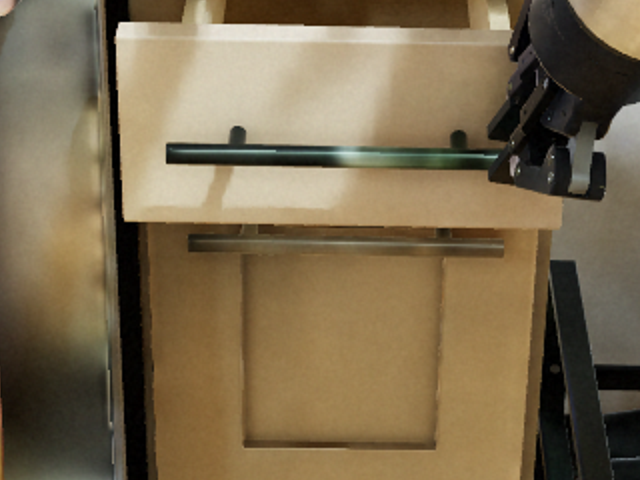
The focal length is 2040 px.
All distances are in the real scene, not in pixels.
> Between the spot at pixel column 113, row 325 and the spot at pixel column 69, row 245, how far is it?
about 0.2 feet
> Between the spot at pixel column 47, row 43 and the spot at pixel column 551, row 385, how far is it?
about 3.1 feet
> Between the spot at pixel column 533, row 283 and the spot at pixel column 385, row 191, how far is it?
about 0.6 feet
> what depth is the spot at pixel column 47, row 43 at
about 3.7 feet
